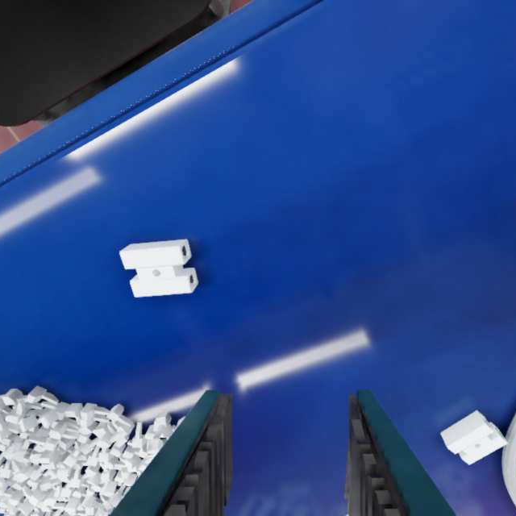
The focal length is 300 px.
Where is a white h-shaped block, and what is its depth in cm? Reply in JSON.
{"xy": [466, 436], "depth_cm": 13.0}
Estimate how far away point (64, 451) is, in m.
0.140
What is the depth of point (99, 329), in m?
0.118
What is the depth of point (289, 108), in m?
0.087
